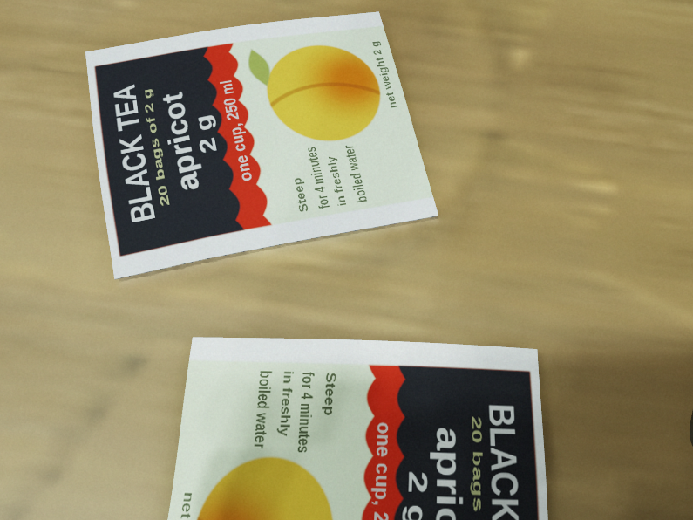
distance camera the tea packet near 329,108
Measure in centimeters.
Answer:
around 17.9 centimeters
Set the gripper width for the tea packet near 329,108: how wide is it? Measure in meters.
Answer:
around 0.066 meters
